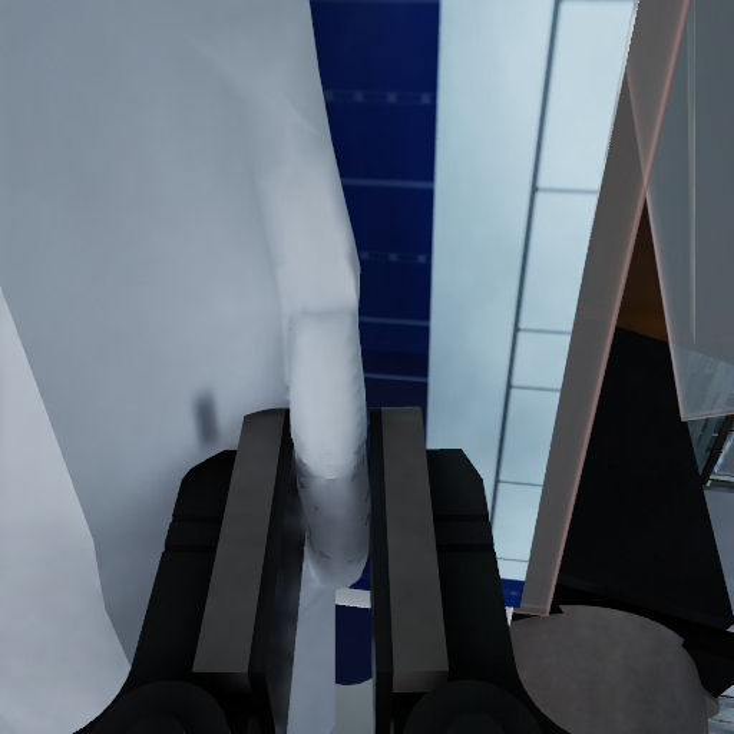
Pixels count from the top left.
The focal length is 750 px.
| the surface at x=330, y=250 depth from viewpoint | 8.7 cm |
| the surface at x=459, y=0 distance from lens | 12.8 cm |
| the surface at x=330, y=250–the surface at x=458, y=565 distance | 3.8 cm |
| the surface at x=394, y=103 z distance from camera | 14.2 cm |
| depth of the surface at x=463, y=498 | 8.8 cm |
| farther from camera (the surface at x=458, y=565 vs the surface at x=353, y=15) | the surface at x=353, y=15 |
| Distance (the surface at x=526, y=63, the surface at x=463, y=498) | 8.5 cm |
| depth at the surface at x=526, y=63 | 13.3 cm |
